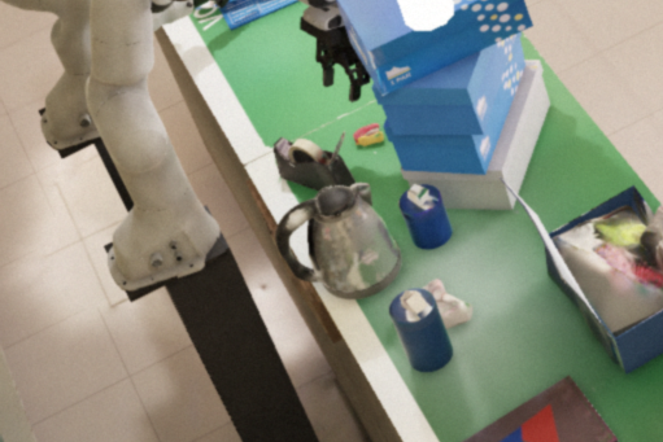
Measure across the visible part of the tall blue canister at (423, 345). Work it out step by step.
True span ≈ 8.4 cm
Endpoints: (404, 352), (448, 336)
Span in pixels = √((448 - 404)² + (352 - 336)²) = 47 px
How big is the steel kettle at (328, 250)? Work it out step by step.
True span ≈ 20.0 cm
Endpoints: (290, 269), (385, 223)
Span in pixels = √((385 - 290)² + (269 - 223)²) = 106 px
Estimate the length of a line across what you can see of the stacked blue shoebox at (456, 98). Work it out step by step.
True span ≈ 13.4 cm
Endpoints: (446, 67), (469, 134)
Span in pixels = √((469 - 446)² + (134 - 67)²) = 71 px
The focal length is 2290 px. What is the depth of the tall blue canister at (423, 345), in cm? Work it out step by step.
Depth = focal length × true span / span in pixels = 2290 × 8.4 / 47 = 409.3 cm
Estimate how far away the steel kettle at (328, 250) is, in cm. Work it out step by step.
Depth = focal length × true span / span in pixels = 2290 × 20.0 / 106 = 432.1 cm
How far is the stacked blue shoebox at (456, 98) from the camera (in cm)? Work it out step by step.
Depth = focal length × true span / span in pixels = 2290 × 13.4 / 71 = 432.2 cm
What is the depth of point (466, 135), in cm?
421.1
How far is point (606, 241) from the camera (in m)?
4.090
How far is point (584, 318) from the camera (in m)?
4.111
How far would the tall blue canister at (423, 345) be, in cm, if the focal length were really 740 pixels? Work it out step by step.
Depth = focal length × true span / span in pixels = 740 × 8.4 / 47 = 132.3 cm
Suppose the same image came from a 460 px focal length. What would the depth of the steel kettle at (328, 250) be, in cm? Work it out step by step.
Depth = focal length × true span / span in pixels = 460 × 20.0 / 106 = 86.8 cm
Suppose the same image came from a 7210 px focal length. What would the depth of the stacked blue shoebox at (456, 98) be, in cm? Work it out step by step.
Depth = focal length × true span / span in pixels = 7210 × 13.4 / 71 = 1360.8 cm
